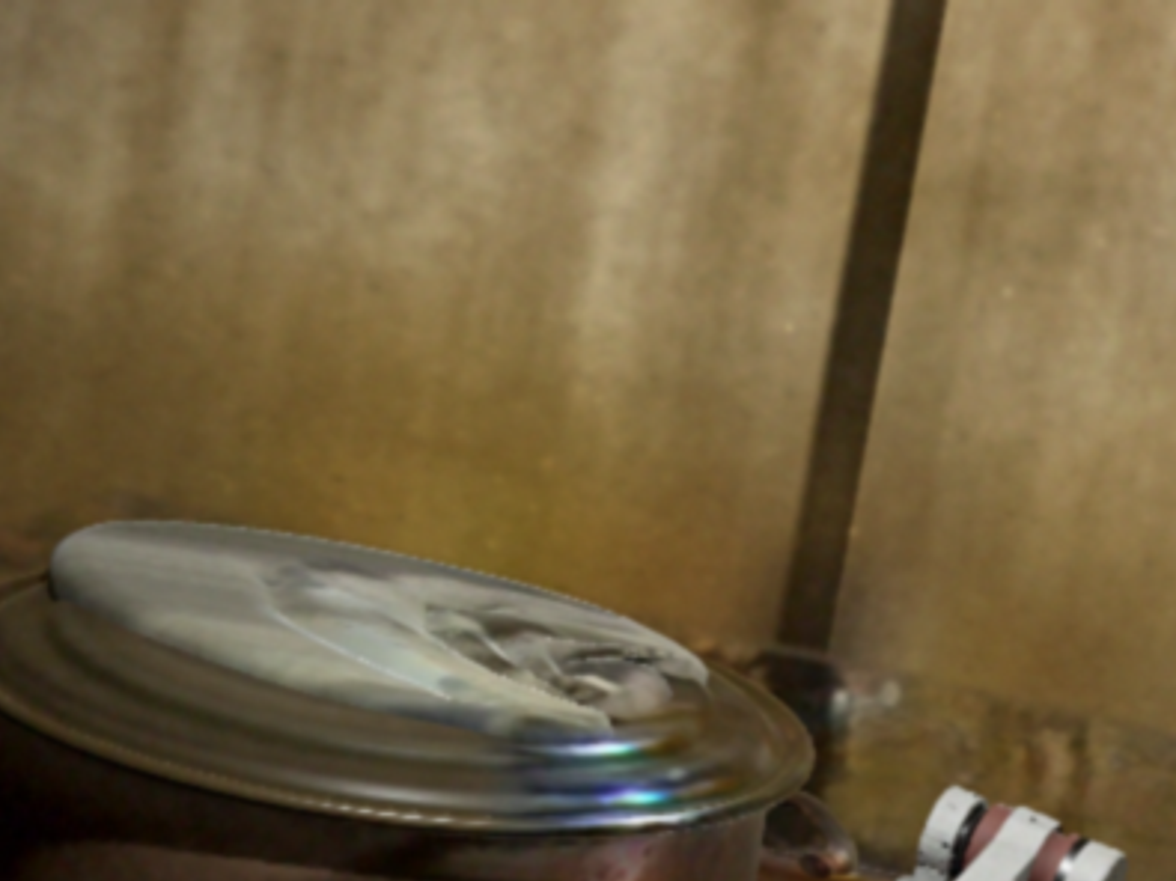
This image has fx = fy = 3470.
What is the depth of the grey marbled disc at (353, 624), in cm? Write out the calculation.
Actual span ≈ 30.8 cm
Opposite edges: (51, 560), (672, 693)
Span in the image = sqrt((672 - 51)^2 + (693 - 560)^2) = 635 px
Distance = focal length * actual span / span in the image = 3470 * 30.8 / 635 = 168.3 cm
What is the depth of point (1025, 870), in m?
1.645
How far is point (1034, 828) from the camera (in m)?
1.660
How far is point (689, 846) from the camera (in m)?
1.549
